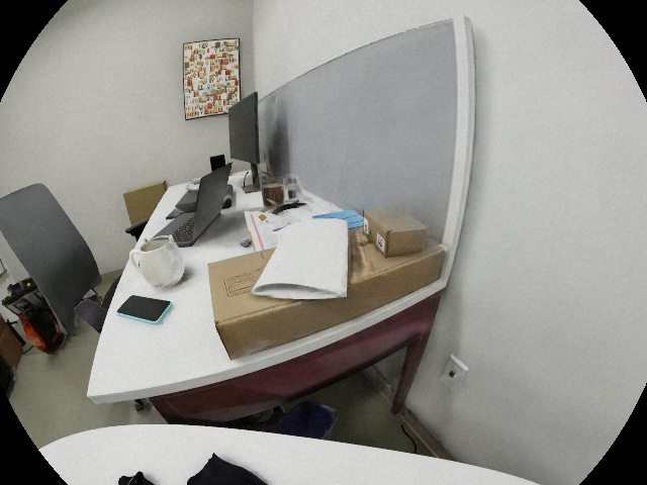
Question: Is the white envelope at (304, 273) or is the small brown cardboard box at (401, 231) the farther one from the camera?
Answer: The small brown cardboard box.

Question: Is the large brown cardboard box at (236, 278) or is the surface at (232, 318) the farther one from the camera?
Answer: The large brown cardboard box at (236, 278).

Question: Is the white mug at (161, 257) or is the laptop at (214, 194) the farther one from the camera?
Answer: The laptop.

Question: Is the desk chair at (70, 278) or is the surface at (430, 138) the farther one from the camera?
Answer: The desk chair at (70, 278).

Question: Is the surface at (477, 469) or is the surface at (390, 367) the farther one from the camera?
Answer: The surface at (390, 367).

